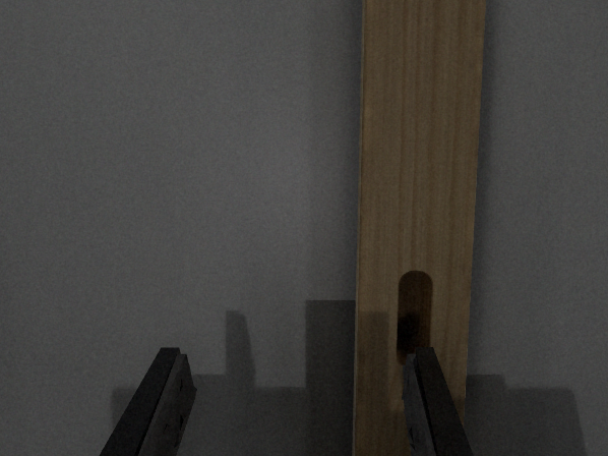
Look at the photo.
range to the point at x=573, y=52 (cm):
15
range to the point at x=129, y=414 (cm):
9
range to the point at x=474, y=268 (cm):
15
range to the point at x=303, y=10 (cm):
15
range to the point at x=236, y=155 (cm):
16
range to the point at x=147, y=406 (cm):
10
